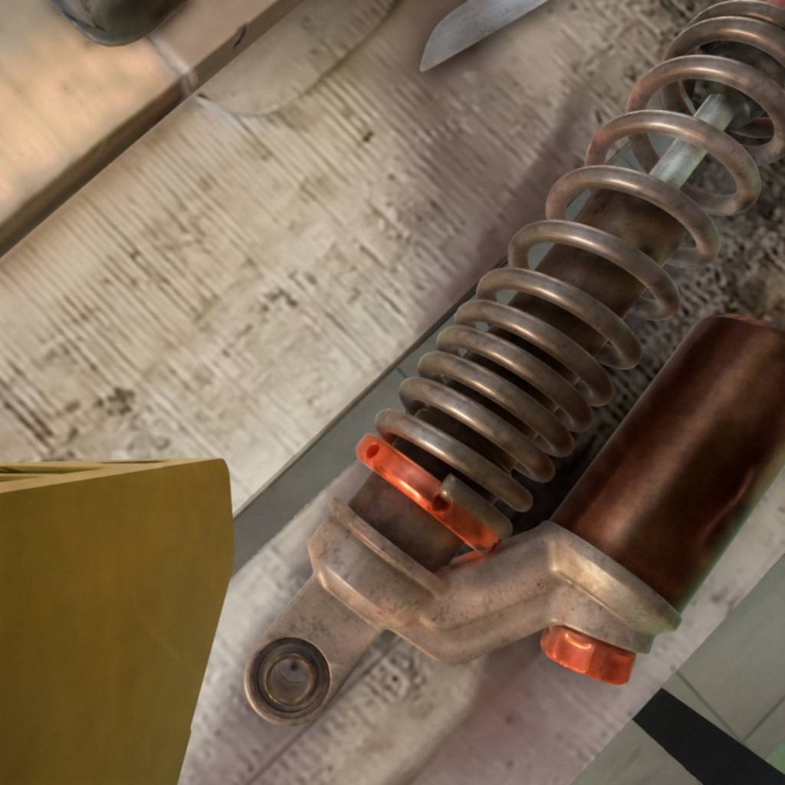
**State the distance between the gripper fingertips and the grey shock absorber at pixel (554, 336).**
~13.7 cm

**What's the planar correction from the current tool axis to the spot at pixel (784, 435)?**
10.7 cm to the right and 4.4 cm down

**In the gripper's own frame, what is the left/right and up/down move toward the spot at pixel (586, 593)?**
4.5 cm to the right and 8.9 cm down

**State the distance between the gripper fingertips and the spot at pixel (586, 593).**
~14.9 cm

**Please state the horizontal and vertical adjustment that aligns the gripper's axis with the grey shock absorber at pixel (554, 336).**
3.5 cm to the right and 1.3 cm down

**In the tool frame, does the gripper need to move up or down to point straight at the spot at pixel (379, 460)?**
down

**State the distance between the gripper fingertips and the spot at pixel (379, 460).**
~13.3 cm

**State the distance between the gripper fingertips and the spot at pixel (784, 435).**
~17.2 cm

